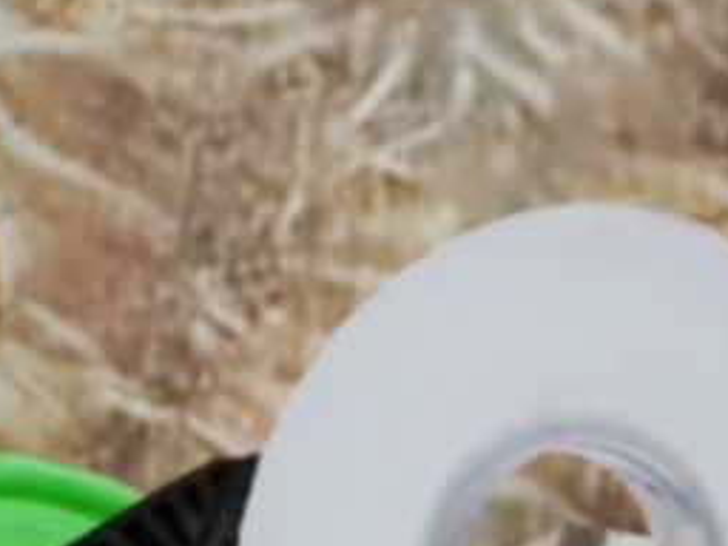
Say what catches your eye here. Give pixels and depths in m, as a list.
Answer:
- white spool (365, 513): 0.112 m

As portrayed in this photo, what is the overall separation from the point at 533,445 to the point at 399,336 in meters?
0.01

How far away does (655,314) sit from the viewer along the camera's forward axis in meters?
0.11

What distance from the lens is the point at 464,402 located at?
0.11m

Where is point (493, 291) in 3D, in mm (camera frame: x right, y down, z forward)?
(9, 1, 114)

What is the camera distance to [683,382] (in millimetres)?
113

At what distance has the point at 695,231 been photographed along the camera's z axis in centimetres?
11.5

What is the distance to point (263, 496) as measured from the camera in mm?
113

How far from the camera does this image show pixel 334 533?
0.368 ft

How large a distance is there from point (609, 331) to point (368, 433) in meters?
0.02

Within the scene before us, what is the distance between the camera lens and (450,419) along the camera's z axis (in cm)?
11.3

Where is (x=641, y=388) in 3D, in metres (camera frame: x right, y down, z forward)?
(0.020, 0.008, 0.113)

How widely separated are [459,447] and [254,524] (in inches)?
0.62

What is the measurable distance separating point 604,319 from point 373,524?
0.88 inches

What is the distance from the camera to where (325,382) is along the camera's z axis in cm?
11.4
